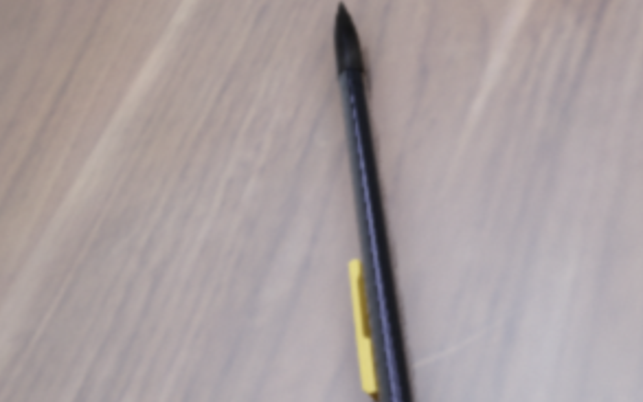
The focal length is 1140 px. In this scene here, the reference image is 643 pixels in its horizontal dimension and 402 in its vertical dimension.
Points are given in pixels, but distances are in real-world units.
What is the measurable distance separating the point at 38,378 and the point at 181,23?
125 millimetres

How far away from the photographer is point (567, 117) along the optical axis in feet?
0.900

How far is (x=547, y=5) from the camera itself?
30.2 cm

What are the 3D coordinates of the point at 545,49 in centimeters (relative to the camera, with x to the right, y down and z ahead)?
(5.7, -3.9, 29.1)

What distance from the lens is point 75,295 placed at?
287 millimetres

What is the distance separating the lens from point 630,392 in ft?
0.736

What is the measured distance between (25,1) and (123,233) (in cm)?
12.6

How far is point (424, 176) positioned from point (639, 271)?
0.058 metres

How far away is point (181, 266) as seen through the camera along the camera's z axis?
28.2 centimetres

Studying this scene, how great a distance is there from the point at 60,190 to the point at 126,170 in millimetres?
20

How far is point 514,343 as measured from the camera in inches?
9.41

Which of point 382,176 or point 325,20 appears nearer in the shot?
point 382,176

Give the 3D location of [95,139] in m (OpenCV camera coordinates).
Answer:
(-0.065, -0.018, 0.324)

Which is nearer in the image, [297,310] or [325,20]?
[297,310]

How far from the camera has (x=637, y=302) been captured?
237mm

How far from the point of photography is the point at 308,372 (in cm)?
25.0
